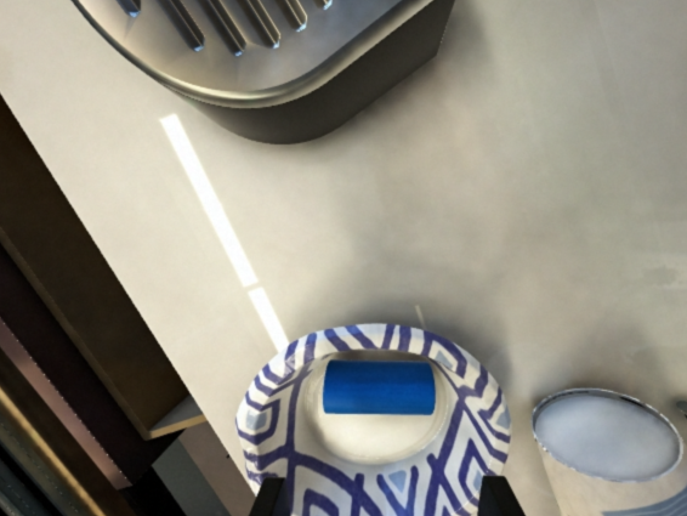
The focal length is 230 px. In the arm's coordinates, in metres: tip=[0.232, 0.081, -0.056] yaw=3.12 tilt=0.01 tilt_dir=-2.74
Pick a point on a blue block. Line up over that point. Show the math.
Blue block: at (387, 381)
Going straight down, the gripper lands at: (382, 410)
Error right in the picture ~ 0.003 m
Error up in the picture ~ 0.015 m
Picture right, in the arm's axes = (cos(yaw), sin(yaw)) = (cos(3.12), sin(3.12)) = (-1.000, 0.022)
Picture up, in the arm's axes = (-sin(yaw), cos(yaw)) = (-0.022, -1.000)
Move = error right * picture right + error up * picture up = 0.003 * (-1.000, 0.022) + 0.015 * (-0.022, -1.000) = (-0.003, -0.015) m
Goal = tip + move = (0.232, 0.081) + (-0.003, -0.015) = (0.229, 0.066) m
Distance to move = sqrt((-0.003)**2 + (-0.015)**2) = 0.015 m
Lined up already (within 0.02 m)? 0.015 < 0.02, so yes
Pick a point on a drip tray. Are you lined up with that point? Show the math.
Drip tray: at (346, 97)
Going straight down, the gripper lands at: (382, 410)
Error right in the picture ~ -0.017 m
Error up in the picture ~ 0.152 m
Picture right, in the arm's axes = (cos(yaw), sin(yaw)) = (cos(3.12), sin(3.12)) = (-1.000, 0.022)
Picture up, in the arm's axes = (-sin(yaw), cos(yaw)) = (-0.022, -1.000)
Move = error right * picture right + error up * picture up = -0.017 * (-1.000, 0.022) + 0.152 * (-0.022, -1.000) = (0.014, -0.152) m
Goal = tip + move = (0.232, 0.081) + (0.014, -0.152) = (0.246, -0.071) m
Distance to move = sqrt(0.014**2 + (-0.152)**2) = 0.153 m
Lined up (within 0.02 m)? 0.153 >= 0.02, so no
